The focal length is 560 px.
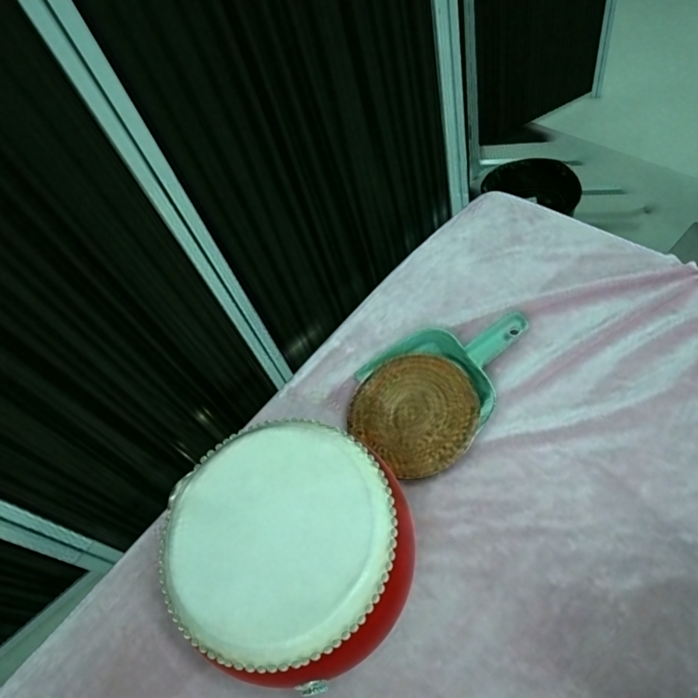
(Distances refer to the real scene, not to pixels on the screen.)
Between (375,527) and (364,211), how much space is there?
0.792 metres

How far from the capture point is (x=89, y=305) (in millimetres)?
871

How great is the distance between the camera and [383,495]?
1.605 ft

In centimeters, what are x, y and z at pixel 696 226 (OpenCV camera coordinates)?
(66.5, -23.4, 107.2)

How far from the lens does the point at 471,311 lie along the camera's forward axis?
72.0 cm

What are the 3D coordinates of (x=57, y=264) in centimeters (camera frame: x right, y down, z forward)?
(-41.7, -12.1, 80.0)

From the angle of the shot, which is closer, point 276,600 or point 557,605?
point 276,600

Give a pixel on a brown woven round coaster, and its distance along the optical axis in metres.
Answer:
(412, 410), 0.648 metres

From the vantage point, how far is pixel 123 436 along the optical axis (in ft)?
3.606

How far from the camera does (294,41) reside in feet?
2.687

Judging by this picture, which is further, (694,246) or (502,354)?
(694,246)

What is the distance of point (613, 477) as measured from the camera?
1.882 feet

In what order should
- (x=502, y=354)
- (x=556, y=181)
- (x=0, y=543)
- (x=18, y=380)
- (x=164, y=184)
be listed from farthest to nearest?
(x=556, y=181), (x=0, y=543), (x=18, y=380), (x=164, y=184), (x=502, y=354)

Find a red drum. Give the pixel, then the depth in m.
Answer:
(270, 603), 0.451 m

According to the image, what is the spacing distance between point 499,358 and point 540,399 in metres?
0.070

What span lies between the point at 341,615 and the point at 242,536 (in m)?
0.109

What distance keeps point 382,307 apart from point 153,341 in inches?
18.16

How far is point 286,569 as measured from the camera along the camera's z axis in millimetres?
462

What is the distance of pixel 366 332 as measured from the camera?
0.737 meters
